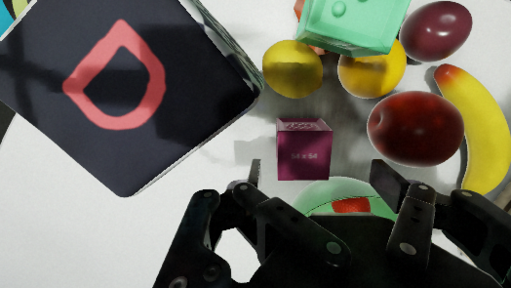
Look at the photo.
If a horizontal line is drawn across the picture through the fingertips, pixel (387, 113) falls above it.
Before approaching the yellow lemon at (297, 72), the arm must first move 11 millimeters to the left and 72 millimeters up.
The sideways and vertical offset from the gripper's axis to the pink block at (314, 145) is 8 millimeters to the right and 3 millimeters up.
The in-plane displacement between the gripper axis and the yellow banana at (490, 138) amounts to 198 millimeters to the right and 5 millimeters up.
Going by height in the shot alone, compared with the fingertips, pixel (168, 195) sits lower.
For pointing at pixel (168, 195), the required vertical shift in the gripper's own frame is down.
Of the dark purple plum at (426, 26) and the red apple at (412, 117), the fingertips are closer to the red apple.
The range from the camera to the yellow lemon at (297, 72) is 175 millimeters.
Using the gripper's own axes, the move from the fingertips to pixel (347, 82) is 39 millimeters to the right, 63 millimeters up and 45 millimeters forward.
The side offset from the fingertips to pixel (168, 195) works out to 175 millimeters to the left.
